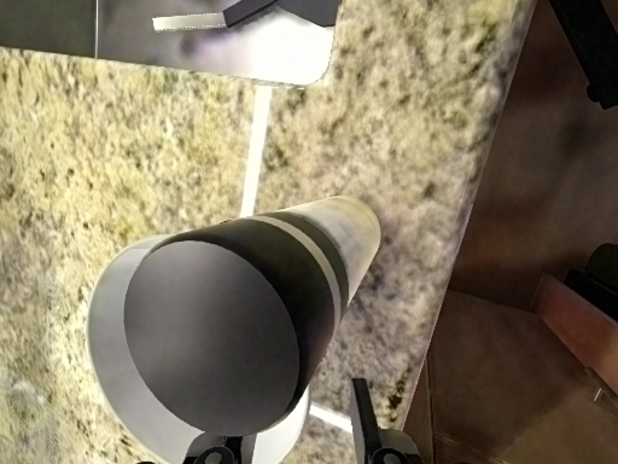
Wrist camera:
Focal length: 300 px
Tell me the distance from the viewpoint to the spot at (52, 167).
approximately 10.2 inches
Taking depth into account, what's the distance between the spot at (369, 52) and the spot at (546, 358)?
approximately 28.4 inches
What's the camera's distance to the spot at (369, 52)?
approximately 6.5 inches
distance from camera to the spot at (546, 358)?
approximately 24.1 inches
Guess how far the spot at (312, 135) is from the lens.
approximately 7.2 inches
